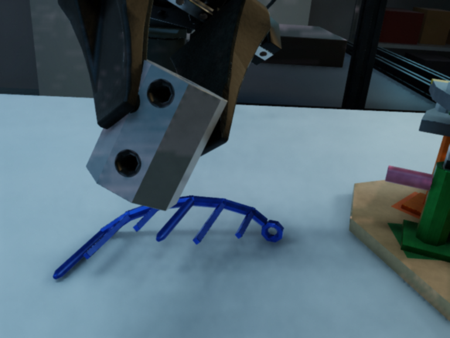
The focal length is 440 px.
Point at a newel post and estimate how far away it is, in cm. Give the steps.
Position in the image: (152, 162)
Opposite edges: (123, 198), (184, 77)
Size in the image = sqrt((184 - 123)**2 + (198 - 77)**2) = 136 px
Actual size ~ 5.1 cm
Depth = focal length * actual size / size in the image = 440 * 5.1 / 136 = 16.5 cm
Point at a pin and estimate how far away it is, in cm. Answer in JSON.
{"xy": [414, 180], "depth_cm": 30.8}
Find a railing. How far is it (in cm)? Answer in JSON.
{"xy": [160, 236], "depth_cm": 27.6}
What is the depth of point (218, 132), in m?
0.188
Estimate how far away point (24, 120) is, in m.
0.532
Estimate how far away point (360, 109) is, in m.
0.767
